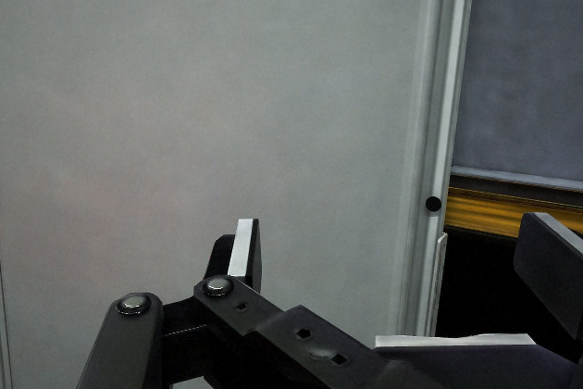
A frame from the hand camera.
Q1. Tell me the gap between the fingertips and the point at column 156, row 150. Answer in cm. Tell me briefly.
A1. Distance is 36.3 centimeters.

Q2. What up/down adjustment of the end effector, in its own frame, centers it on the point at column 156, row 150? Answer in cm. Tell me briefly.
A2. Shift 6.9 centimeters down.

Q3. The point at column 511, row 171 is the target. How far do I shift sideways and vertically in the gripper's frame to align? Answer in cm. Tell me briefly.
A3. It's 13.9 centimeters right and 4.5 centimeters down.

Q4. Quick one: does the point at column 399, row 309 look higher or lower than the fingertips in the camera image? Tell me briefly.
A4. The point at column 399, row 309 is lower in the camera image.

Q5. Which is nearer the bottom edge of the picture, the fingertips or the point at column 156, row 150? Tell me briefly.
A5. The fingertips are closer to the bottom edge than the point at column 156, row 150.

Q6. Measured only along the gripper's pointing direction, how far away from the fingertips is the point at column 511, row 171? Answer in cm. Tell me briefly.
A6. That'd be 18.4 centimeters.

